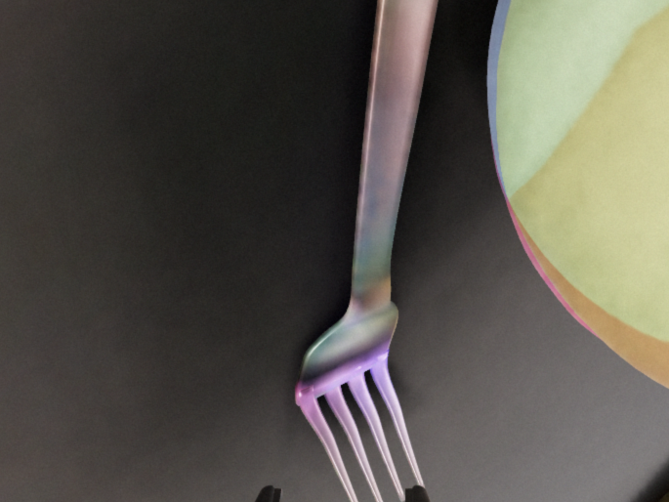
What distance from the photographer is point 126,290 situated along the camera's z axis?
22.3 cm

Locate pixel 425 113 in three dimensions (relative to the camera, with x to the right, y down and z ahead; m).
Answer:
(0.017, -0.026, 0.241)

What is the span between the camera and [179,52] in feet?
0.642

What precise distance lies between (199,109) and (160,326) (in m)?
0.048

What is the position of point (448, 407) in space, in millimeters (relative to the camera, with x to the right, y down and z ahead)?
(29, 40, 324)

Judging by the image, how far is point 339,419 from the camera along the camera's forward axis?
283mm

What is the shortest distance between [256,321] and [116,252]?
44 mm

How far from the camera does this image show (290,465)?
295mm

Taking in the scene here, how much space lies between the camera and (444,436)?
0.333 meters

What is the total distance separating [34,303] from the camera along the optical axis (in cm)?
21.2

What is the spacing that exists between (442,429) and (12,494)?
4.91 inches

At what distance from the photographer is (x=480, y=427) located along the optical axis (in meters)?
0.343

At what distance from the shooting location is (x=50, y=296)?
0.700 feet

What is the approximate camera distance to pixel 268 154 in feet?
0.730

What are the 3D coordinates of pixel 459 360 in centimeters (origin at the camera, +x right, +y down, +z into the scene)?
(3.0, 2.7, 31.2)

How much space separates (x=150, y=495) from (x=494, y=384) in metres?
0.102

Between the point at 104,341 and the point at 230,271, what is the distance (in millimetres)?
26

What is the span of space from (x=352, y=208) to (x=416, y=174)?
1.5cm
